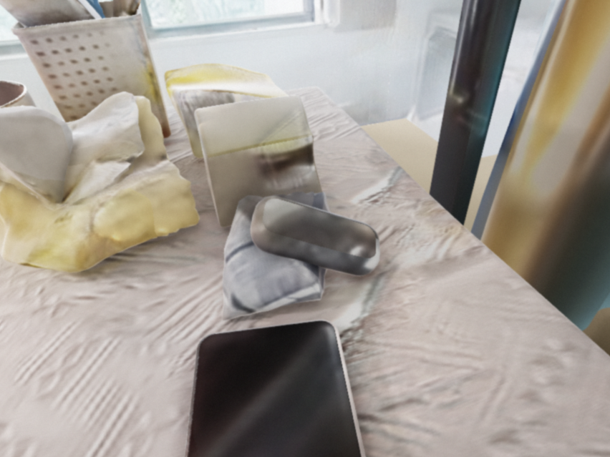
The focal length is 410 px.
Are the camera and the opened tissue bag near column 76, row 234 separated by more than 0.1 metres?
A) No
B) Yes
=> B)
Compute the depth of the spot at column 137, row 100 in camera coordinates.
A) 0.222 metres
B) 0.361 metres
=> B)
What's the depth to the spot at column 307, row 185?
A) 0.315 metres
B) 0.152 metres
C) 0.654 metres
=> A)
